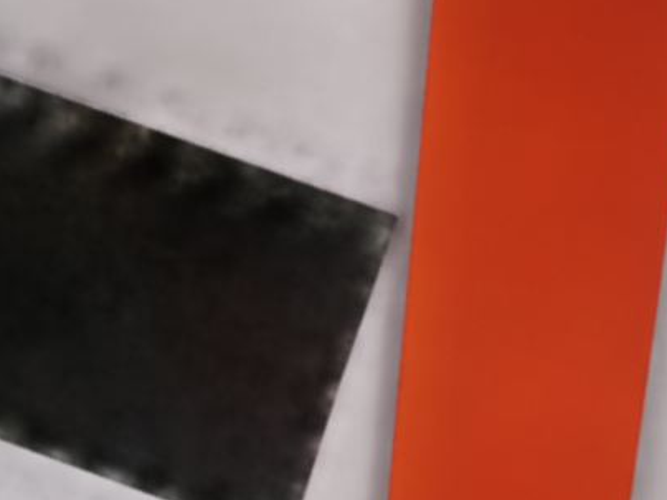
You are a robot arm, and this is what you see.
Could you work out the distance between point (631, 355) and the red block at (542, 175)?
~2.2 cm
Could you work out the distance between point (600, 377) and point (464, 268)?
~1.9 cm
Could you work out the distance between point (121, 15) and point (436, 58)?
~4.4 cm
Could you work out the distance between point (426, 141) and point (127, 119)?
~4.3 cm
